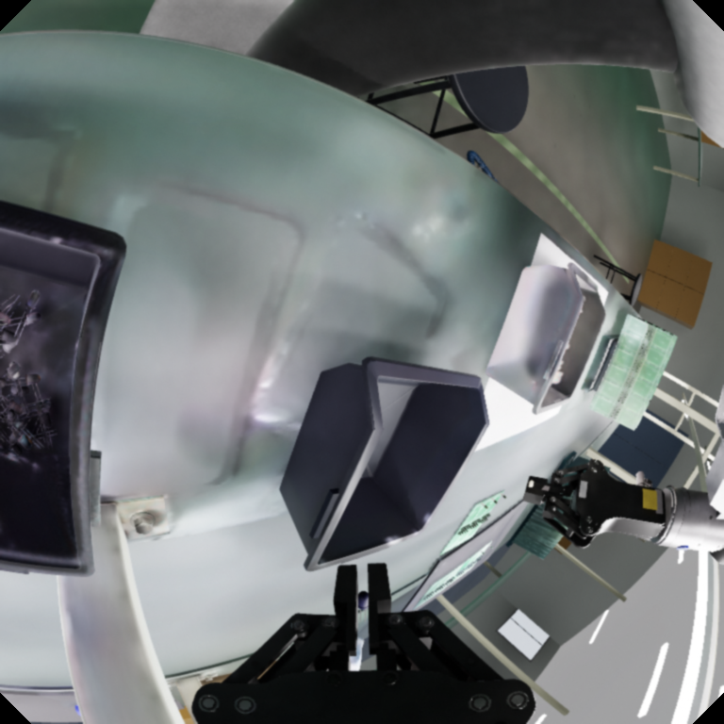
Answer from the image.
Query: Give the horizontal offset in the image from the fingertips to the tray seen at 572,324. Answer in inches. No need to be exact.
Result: Right: 8 inches
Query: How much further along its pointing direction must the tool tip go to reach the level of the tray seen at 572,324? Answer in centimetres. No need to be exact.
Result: 17 centimetres
